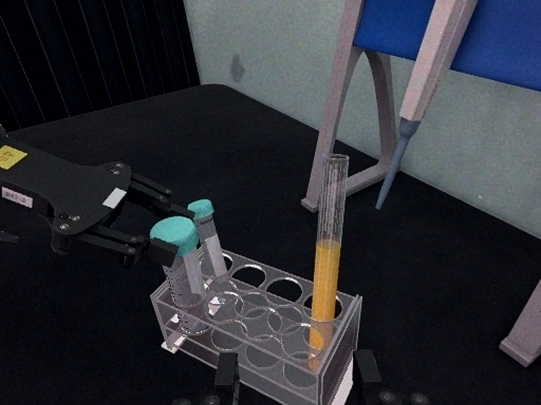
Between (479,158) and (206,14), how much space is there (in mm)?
711

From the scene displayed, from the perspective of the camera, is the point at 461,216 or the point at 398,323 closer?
the point at 398,323

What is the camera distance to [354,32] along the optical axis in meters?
0.427

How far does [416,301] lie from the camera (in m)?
0.398

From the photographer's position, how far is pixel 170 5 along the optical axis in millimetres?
962

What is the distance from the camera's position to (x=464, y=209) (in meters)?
0.516

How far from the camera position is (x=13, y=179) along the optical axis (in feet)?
0.860

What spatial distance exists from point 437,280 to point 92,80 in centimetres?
90.7

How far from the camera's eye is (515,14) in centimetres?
30.5

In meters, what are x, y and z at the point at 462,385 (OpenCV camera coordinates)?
(0.156, 0.149, 0.325)

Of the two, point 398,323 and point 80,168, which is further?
point 398,323

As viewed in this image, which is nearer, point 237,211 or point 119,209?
point 119,209

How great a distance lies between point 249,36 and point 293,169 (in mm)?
355

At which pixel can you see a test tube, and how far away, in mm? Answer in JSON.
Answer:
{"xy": [331, 217], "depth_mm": 283}

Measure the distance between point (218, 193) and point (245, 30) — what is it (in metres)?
0.419

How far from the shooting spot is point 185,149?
701 millimetres

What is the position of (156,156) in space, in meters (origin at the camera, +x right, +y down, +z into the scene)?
(-0.195, -0.079, 0.684)

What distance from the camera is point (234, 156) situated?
66.9 cm

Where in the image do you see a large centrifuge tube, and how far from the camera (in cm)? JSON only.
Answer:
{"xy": [185, 272], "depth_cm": 30.0}
